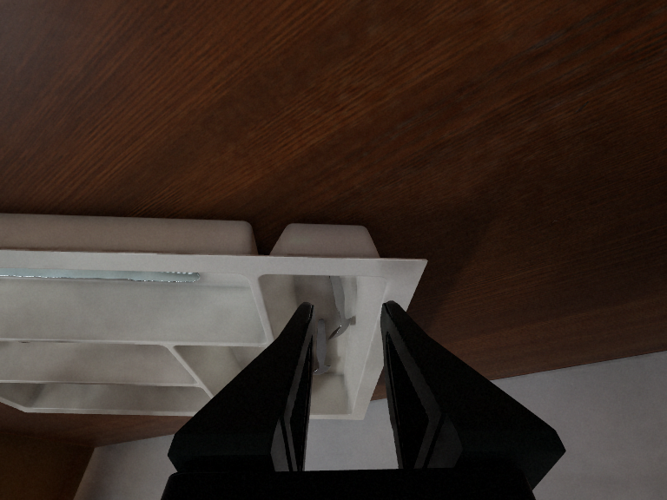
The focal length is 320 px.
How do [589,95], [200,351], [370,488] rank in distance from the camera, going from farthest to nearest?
[200,351] > [589,95] > [370,488]

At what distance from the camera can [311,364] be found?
0.129 m

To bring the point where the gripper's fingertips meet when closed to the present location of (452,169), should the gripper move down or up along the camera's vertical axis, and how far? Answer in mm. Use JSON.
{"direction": "up", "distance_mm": 72}

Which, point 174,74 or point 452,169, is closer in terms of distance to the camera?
point 174,74

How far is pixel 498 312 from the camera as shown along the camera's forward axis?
302 mm

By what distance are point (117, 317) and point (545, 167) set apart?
317 millimetres

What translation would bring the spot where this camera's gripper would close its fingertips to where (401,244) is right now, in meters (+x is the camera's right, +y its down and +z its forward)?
(0.043, -0.030, 0.090)

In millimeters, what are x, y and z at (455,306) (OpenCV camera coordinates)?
(112, 52, 297)

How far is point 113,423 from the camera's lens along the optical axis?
2.213 ft

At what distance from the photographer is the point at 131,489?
728 mm

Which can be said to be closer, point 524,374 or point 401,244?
point 401,244

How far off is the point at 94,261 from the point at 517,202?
0.244 m

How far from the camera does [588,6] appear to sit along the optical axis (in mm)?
125

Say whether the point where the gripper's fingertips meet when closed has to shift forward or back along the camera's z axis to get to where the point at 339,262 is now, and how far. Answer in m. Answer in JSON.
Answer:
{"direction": "forward", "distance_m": 0.026}

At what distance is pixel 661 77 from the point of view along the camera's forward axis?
14.4 cm

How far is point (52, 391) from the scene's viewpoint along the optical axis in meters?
0.408

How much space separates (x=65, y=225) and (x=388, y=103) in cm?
20.9

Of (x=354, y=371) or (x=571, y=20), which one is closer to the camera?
(x=571, y=20)

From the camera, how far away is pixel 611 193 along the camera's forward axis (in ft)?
0.636

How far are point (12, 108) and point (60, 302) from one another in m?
0.164

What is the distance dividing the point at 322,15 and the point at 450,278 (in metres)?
0.204

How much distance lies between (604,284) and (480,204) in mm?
156

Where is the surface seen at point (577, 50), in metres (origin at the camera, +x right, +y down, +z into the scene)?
(0.103, -0.084, 0.137)

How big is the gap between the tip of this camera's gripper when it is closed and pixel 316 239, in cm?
6.9

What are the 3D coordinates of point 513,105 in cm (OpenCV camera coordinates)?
(8.6, -6.9, 15.5)

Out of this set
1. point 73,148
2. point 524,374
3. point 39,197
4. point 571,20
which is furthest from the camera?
point 524,374

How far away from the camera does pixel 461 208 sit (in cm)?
20.5
